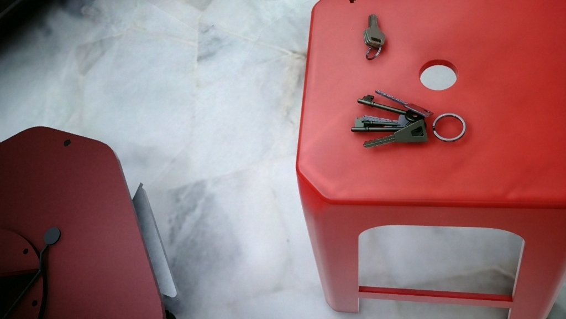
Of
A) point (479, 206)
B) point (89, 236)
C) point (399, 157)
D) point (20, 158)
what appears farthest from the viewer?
point (20, 158)

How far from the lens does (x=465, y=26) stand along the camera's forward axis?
50.8cm

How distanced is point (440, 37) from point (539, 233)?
0.217 metres

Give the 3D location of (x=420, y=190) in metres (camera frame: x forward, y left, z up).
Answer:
(0.447, -0.125, -0.028)

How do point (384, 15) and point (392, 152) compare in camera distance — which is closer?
point (392, 152)

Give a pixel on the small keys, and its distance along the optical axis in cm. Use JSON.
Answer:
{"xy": [375, 36], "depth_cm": 51.4}

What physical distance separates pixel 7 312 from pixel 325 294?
1.565ft

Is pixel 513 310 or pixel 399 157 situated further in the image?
pixel 513 310

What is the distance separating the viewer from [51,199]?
79.9 centimetres

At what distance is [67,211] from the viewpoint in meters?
0.782

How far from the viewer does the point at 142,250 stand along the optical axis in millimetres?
721

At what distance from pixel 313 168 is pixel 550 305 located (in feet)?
1.451

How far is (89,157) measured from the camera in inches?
32.16

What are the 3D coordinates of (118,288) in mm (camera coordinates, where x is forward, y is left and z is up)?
(704, 237, -184)

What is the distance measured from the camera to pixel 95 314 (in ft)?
2.282

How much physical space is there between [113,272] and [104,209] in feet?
0.347

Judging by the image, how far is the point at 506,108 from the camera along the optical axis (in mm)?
460

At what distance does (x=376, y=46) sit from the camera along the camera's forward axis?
51.2cm
